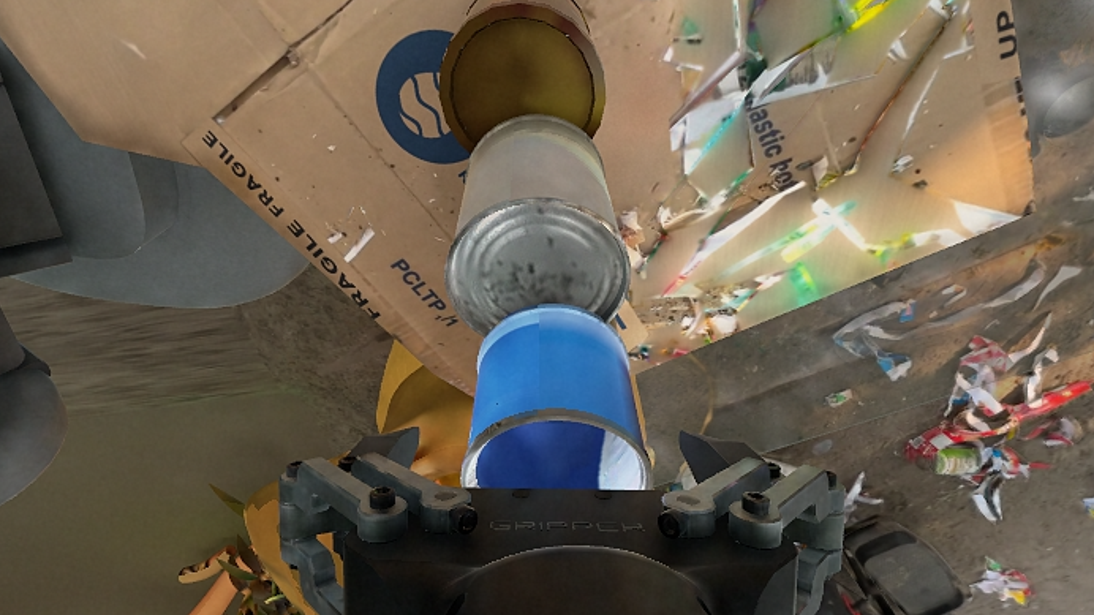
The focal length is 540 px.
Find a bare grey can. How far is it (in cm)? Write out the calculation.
Position in the image: (571, 233)
Edge pixels: (455, 232), (614, 213)
Size in pixels = √((614 − 455)² + (232 − 213)²) = 160 px
Real size ≈ 6.4 cm
Distance = focal length × real size ÷ size in pixels = 540 × 6.4 ÷ 160 = 21.6 cm
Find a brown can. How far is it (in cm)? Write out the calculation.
Position in the image: (554, 54)
Edge pixels: (439, 70), (597, 51)
Size in pixels = √((597 − 439)² + (70 − 51)²) = 159 px
Real size ≈ 7.7 cm
Distance = focal length × real size ÷ size in pixels = 540 × 7.7 ÷ 159 = 26.2 cm
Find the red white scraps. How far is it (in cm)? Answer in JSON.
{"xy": [992, 437], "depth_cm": 123.3}
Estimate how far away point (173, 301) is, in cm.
73.8
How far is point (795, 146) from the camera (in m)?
0.395
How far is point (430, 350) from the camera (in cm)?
52.5
